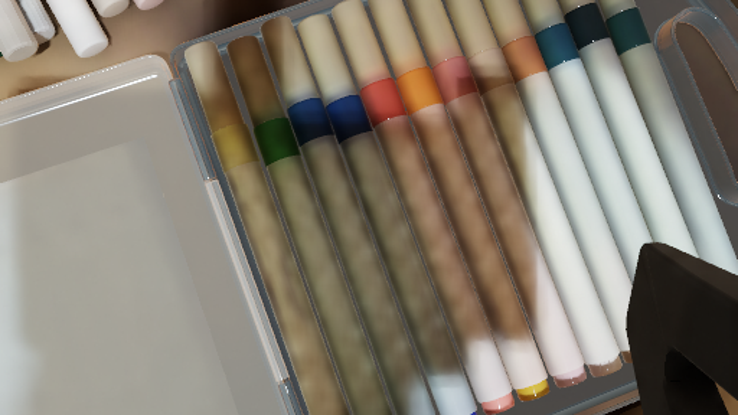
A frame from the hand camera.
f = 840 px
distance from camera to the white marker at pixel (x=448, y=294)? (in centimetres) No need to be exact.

I'd estimate 24 centimetres.

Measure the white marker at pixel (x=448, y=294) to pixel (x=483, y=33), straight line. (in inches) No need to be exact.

Looks like 3 inches.

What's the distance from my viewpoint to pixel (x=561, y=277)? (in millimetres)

The depth is 244 millimetres.

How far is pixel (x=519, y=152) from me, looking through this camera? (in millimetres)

About 246 millimetres from the camera.

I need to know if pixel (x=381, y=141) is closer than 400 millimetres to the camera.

Yes.

